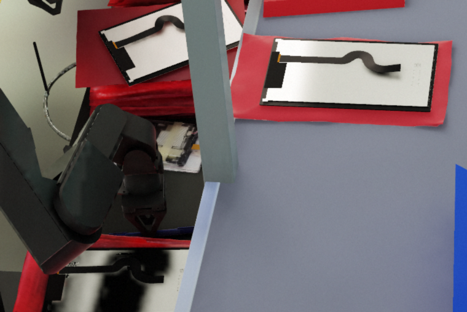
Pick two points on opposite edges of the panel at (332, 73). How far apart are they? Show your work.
Real size ≈ 22.7 cm
Opposite edges: (266, 71), (434, 77)
Size in pixels = √((434 - 266)² + (77 - 71)²) = 168 px
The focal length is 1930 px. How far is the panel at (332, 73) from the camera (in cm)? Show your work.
Depth = focal length · real size / size in pixels = 1930 · 22.7 / 168 = 260.8 cm
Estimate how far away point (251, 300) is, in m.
2.317
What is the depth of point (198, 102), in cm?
238.3
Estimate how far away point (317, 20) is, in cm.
271.0
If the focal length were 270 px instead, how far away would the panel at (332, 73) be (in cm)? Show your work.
Depth = focal length · real size / size in pixels = 270 · 22.7 / 168 = 36.5 cm
